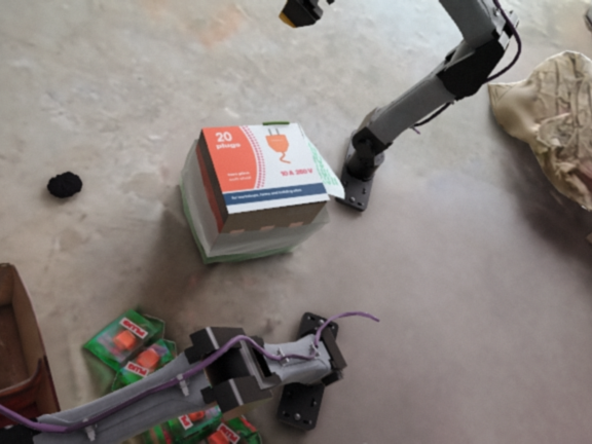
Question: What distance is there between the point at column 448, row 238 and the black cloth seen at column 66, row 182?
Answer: 78.2 cm.

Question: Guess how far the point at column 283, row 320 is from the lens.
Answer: 111.7 cm.

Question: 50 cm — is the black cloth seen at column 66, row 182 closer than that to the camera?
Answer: No.

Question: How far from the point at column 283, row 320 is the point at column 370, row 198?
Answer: 35.2 cm.

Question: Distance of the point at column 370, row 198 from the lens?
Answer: 131.4 cm.

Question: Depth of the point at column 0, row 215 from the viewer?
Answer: 103.9 cm.

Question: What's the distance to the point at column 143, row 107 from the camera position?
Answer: 123.6 cm.

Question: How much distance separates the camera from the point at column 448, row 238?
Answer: 133.2 cm.

